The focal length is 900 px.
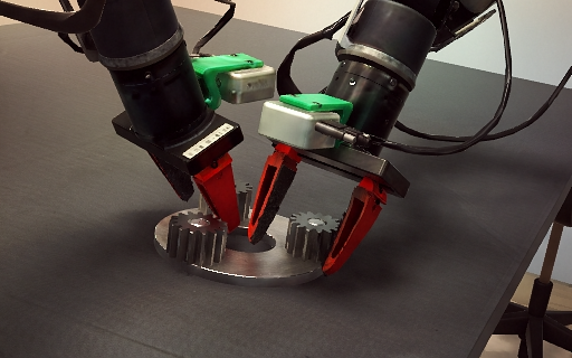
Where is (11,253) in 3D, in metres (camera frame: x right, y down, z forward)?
(-0.194, 0.052, 0.638)

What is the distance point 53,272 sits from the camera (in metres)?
0.618

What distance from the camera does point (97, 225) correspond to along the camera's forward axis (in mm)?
708

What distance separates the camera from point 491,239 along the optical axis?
0.803m

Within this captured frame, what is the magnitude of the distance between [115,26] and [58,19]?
0.662ft

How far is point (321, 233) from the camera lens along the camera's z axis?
0.670 m

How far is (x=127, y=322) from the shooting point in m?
0.566

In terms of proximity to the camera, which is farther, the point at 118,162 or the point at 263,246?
the point at 118,162

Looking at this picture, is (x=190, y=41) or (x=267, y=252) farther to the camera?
(x=190, y=41)

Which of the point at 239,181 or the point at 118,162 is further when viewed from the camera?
the point at 118,162

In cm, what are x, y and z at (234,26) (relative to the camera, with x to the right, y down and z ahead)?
(-9.9, -29.2, 173.0)

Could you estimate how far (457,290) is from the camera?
68.7cm

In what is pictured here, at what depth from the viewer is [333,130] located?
593mm

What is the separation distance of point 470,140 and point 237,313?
0.193m

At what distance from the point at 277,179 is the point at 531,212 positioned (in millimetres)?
329

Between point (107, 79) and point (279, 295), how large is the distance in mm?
620

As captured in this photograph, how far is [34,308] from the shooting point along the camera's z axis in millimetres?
567
